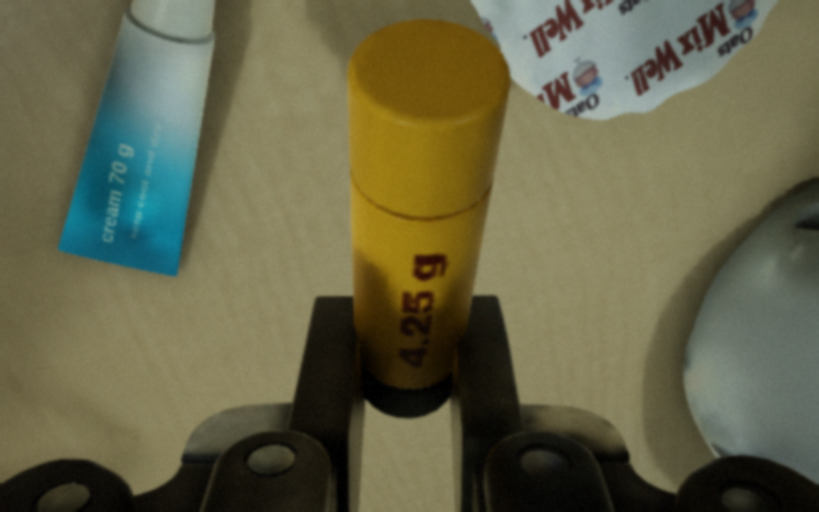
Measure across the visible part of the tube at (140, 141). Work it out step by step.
Real span ≈ 4.0 cm
Endpoints: (91, 128), (196, 156)
Span in pixels = √((196 − 91)² + (156 − 128)²) = 109 px
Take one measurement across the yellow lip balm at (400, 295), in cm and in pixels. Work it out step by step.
Real span ≈ 1.5 cm
Endpoints: (353, 293), (471, 298)
Span in pixels = √((471 − 353)² + (298 − 293)²) = 118 px
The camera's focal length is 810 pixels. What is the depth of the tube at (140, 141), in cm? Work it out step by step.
Depth = focal length × real span ÷ span in pixels = 810 × 4.0 ÷ 109 = 29.7 cm
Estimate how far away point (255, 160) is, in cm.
34.0
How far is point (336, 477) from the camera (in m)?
0.092
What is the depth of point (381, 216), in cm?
8.6
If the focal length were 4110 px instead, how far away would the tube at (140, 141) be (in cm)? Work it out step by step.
Depth = focal length × real span ÷ span in pixels = 4110 × 4.0 ÷ 109 = 150.8 cm
